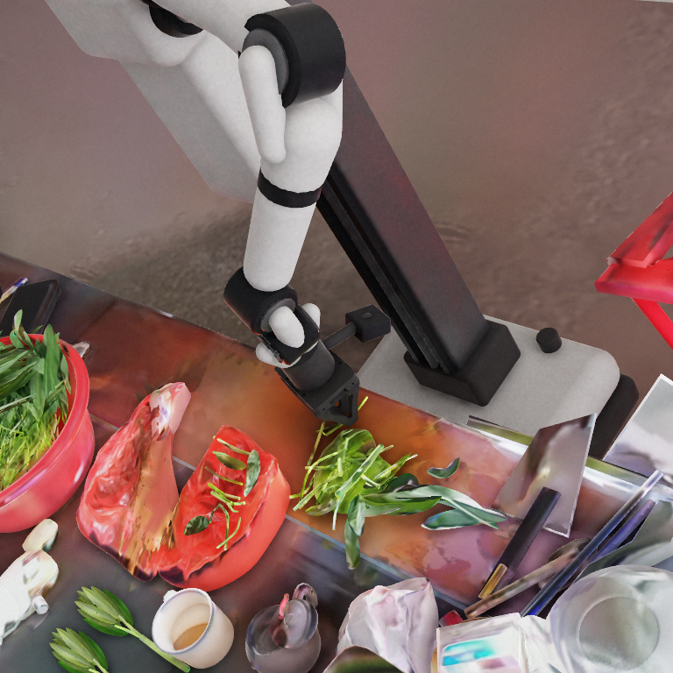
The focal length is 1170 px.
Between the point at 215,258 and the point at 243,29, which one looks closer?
the point at 243,29

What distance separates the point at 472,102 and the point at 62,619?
1858 millimetres

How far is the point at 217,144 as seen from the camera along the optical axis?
1520 millimetres

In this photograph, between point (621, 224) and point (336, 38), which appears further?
point (621, 224)

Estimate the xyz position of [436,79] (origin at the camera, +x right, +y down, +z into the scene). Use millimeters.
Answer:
(262, -671, 3042)

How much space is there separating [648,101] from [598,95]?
134mm

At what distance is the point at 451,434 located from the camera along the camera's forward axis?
1.382 m

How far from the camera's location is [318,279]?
275.3 centimetres

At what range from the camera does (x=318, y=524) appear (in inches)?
54.49

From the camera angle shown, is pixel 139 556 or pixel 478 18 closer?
pixel 139 556

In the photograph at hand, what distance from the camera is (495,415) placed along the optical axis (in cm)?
201.3

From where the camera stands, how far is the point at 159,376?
167.7 cm

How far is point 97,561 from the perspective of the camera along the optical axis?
4.957ft

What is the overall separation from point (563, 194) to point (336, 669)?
5.528ft

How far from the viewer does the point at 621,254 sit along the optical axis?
184.8 centimetres

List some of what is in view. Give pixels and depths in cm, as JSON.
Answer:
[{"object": "leftover leaf", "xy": [199, 526], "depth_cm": 141.3}, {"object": "white mug", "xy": [197, 634], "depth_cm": 132.1}, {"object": "leafy shoot", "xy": [71, 645], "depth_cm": 143.1}, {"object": "flat angular slab", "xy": [553, 464], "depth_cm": 128.9}, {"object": "long thin rod", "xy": [600, 534], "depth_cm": 119.5}]

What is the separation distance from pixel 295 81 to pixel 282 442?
0.574m

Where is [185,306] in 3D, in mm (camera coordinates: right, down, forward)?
(-377, -75, 2907)
